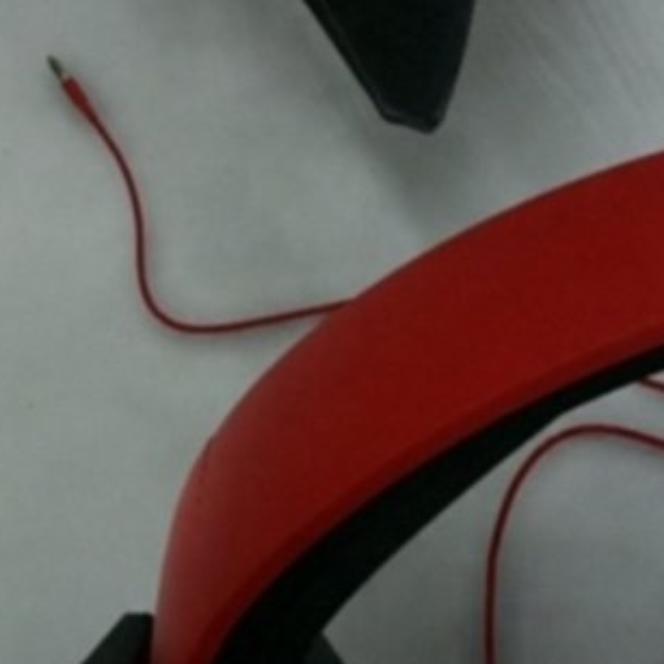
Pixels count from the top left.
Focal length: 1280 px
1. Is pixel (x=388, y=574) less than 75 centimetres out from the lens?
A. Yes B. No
A
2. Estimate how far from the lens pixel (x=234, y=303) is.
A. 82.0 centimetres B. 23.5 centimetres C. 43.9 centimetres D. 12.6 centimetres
C
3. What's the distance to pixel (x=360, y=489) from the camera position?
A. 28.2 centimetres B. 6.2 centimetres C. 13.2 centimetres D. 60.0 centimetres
C
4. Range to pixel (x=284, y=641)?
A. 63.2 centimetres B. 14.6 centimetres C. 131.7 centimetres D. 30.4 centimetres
B
